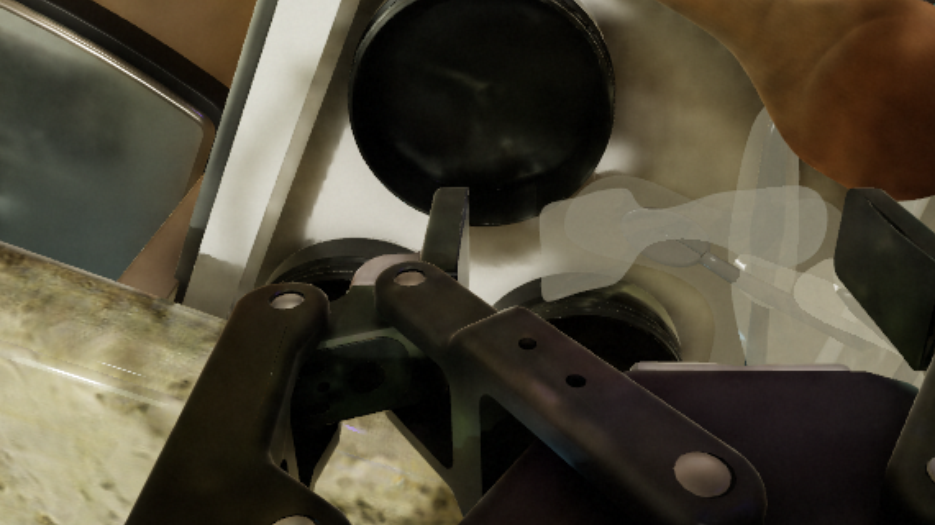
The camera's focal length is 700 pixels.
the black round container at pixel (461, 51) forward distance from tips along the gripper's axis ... 9.7 cm
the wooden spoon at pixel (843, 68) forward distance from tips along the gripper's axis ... 8.6 cm
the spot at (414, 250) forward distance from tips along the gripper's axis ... 11.0 cm
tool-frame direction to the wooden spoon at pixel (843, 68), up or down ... up
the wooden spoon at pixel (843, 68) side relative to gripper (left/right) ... right
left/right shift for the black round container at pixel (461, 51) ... left by 5.1 cm
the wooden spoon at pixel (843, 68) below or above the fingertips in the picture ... above
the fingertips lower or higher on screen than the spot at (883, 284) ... higher
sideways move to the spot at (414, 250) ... left by 7.4 cm
